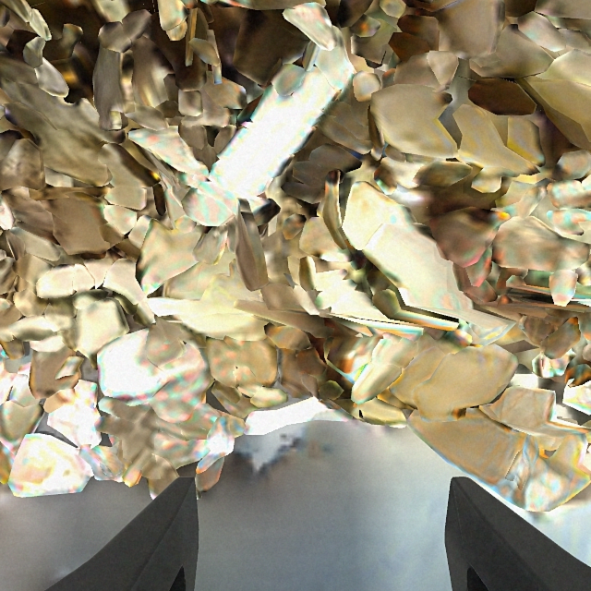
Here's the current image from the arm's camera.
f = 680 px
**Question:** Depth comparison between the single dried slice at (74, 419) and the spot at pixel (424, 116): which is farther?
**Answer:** The single dried slice at (74, 419) is further away.

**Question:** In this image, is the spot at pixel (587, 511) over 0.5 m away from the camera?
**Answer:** no

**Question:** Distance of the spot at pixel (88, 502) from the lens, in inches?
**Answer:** That's 9.9 in.

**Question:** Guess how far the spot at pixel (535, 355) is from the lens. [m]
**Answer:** About 0.229 m from the camera.

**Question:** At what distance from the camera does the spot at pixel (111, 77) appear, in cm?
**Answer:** It's about 18.0 cm away.

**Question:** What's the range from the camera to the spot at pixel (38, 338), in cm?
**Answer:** Approximately 24.5 cm.

